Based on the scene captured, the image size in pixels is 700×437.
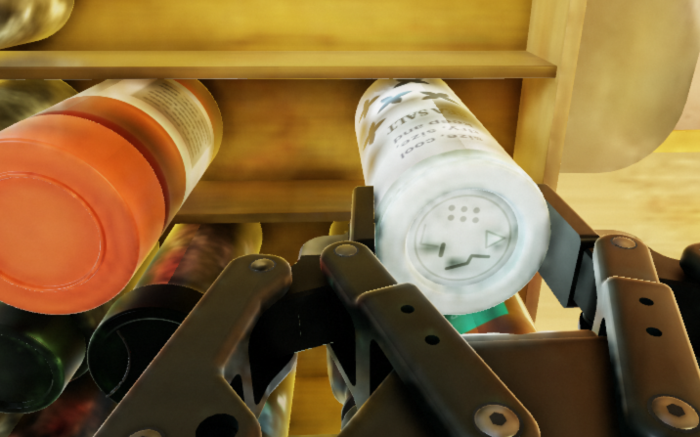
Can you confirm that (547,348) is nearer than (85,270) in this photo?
Yes

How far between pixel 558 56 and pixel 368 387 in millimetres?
161

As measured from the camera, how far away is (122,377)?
0.194 metres

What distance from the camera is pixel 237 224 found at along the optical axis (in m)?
0.256

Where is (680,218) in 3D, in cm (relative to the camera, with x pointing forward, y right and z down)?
(129.8, 82.1, 0.0)

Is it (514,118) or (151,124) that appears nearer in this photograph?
(151,124)

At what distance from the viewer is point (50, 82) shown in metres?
0.241

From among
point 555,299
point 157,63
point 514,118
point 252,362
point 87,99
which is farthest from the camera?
point 555,299

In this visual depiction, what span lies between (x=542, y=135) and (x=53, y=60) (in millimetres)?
206

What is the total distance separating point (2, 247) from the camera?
0.510 feet

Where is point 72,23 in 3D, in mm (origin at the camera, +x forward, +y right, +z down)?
(240, -122, -86)

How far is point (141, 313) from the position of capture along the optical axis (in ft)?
0.596

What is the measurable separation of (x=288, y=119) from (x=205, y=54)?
47 millimetres

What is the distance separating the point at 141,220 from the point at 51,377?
3.44 inches

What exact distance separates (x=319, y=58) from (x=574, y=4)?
102 mm

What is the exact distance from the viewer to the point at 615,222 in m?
1.301

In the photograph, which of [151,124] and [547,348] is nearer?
[547,348]

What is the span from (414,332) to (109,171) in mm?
102

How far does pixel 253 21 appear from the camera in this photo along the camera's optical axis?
0.240 metres

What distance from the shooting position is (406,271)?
5.89 inches

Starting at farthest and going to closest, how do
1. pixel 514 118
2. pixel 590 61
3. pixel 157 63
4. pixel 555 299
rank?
pixel 555 299 → pixel 590 61 → pixel 514 118 → pixel 157 63

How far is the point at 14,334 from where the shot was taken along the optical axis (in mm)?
190

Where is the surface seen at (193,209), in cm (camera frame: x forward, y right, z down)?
(24.2, -7.0, -0.4)
